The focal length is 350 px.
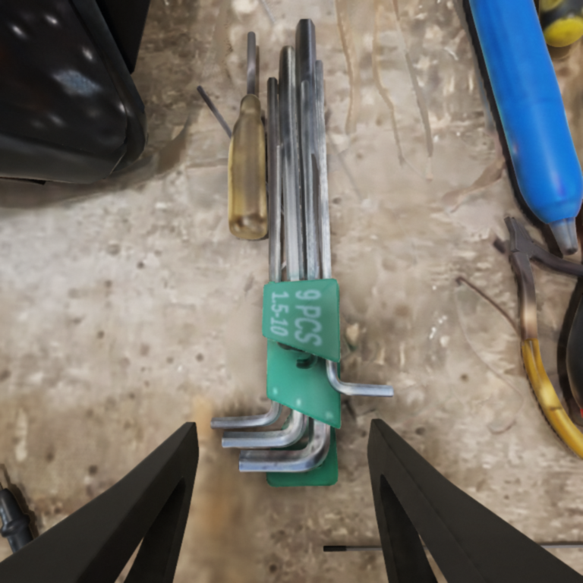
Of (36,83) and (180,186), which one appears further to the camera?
(180,186)

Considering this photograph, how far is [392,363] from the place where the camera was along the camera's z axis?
0.182m

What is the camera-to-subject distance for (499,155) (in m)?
0.192

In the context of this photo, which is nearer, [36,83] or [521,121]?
[36,83]

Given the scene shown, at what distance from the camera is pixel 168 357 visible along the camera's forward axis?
184 millimetres

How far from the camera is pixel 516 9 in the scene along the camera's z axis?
0.172 metres

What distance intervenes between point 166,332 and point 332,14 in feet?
0.667

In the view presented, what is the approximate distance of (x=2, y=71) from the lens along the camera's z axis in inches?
4.33

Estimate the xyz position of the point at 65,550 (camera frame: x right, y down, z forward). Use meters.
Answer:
(-0.035, 0.040, 0.055)

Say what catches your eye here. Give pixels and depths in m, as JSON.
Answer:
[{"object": "thin metal rod", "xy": [211, 104], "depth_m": 0.196}, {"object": "blue solder sucker", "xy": [558, 163], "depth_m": 0.164}, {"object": "yellow handled side cutters", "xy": [575, 442], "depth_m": 0.167}, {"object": "amber small screwdriver", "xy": [248, 139], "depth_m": 0.177}]

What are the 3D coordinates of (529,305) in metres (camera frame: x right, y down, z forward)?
(0.119, 0.007, 0.177)

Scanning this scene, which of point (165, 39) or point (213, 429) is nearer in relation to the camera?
point (213, 429)

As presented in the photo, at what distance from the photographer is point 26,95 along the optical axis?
0.392 feet

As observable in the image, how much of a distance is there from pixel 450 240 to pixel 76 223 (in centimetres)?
20.2

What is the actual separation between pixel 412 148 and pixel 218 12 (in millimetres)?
139

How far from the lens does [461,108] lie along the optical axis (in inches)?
7.70

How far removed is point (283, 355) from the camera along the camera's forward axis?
0.557ft

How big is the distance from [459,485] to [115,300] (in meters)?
0.199
